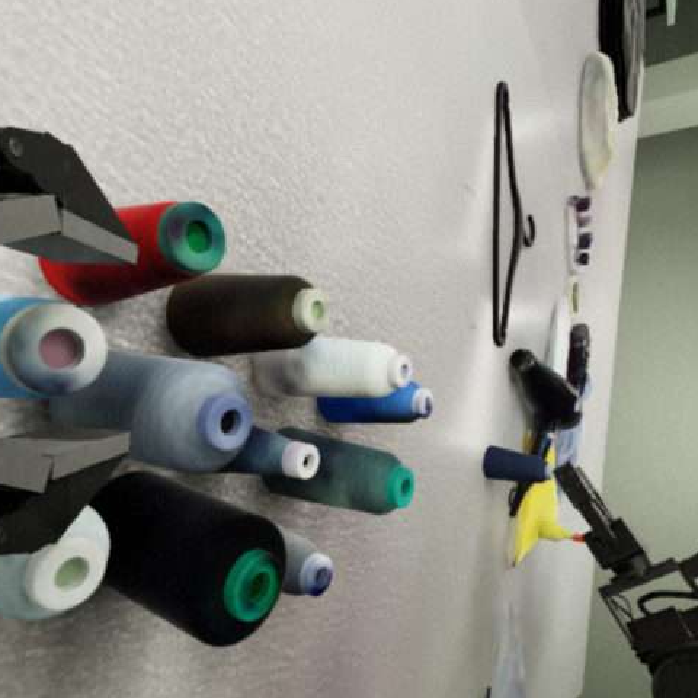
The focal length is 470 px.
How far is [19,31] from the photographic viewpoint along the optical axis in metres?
0.225

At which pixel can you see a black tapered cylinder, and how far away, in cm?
[191, 544], 20.1 cm

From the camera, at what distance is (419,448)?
0.565 metres

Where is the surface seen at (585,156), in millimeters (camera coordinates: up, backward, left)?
(464, -1187, -570)

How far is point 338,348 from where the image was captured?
0.313 m

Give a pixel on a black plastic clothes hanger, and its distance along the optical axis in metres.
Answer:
(498, 336), 0.747 metres

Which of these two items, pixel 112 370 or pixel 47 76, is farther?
pixel 47 76

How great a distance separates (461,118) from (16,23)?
0.535 meters

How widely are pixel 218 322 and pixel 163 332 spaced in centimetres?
4.9

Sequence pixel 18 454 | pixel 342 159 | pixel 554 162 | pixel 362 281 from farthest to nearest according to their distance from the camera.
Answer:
pixel 554 162, pixel 362 281, pixel 342 159, pixel 18 454

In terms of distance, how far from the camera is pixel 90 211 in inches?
4.83

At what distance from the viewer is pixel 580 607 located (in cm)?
141.0

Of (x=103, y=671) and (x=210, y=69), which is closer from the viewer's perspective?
(x=103, y=671)

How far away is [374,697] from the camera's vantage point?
19.53 inches

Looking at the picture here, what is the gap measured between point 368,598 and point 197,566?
0.346 m

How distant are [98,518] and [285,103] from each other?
0.327 m

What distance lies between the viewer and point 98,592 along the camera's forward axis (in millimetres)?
257

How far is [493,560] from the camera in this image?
0.786m

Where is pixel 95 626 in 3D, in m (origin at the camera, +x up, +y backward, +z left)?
(-0.157, -0.256, 0.144)
